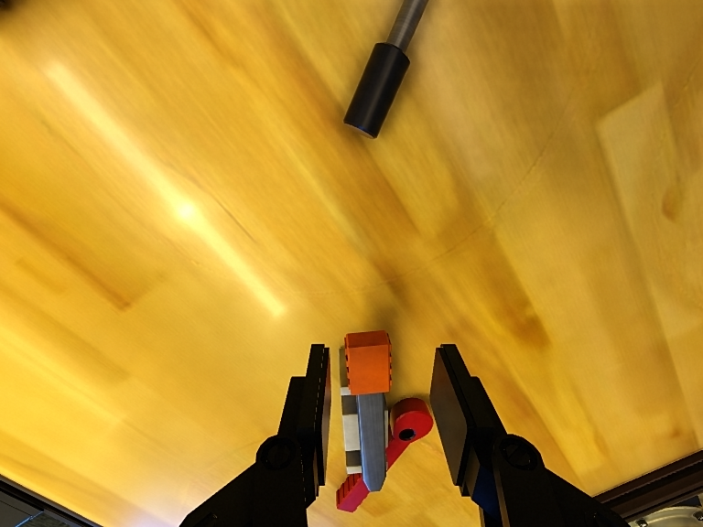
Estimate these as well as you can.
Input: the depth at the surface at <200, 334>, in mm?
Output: 203 mm.
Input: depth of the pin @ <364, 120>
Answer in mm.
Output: 140 mm.
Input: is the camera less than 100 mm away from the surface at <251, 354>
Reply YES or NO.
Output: NO.
